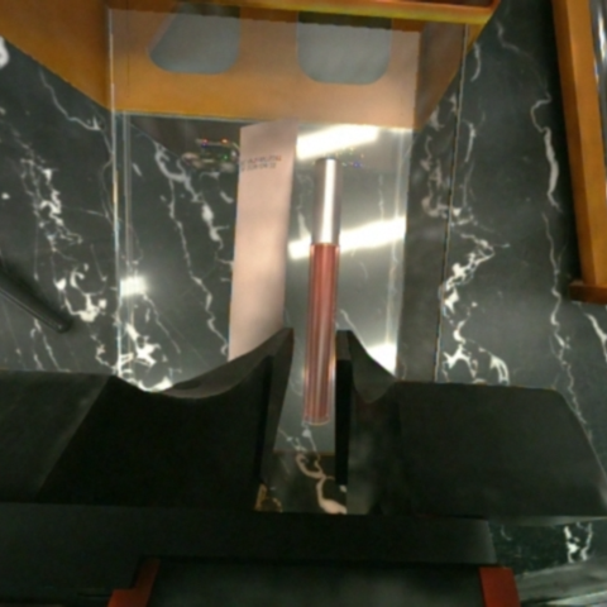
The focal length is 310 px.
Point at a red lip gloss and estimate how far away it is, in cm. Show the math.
Pixel: (320, 345)
Endpoints: (315, 424), (325, 243)
Apparent size = sqrt((325 - 315)**2 + (424 - 243)**2) = 181 px
Actual size ~ 9.2 cm
Distance from the camera = focal length * actual size / apparent size = 310 * 9.2 / 181 = 15.8 cm
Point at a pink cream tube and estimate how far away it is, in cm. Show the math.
Pixel: (253, 329)
Endpoints: (235, 237), (288, 240)
Apparent size = sqrt((288 - 235)**2 + (240 - 237)**2) = 53 px
Actual size ~ 2.6 cm
Distance from the camera = focal length * actual size / apparent size = 310 * 2.6 / 53 = 15.2 cm
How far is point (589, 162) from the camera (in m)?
0.21
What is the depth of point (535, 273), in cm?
24.7
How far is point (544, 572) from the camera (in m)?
0.29
